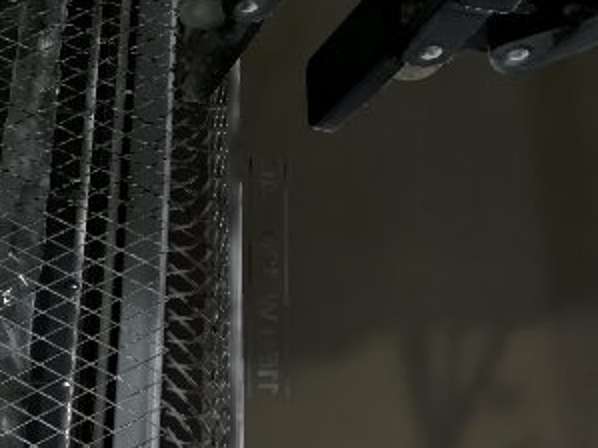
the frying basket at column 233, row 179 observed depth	0.210 metres.
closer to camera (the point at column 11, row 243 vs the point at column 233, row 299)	The point at column 233, row 299.
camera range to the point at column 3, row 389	0.215 metres.
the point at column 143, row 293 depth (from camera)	0.328 metres.
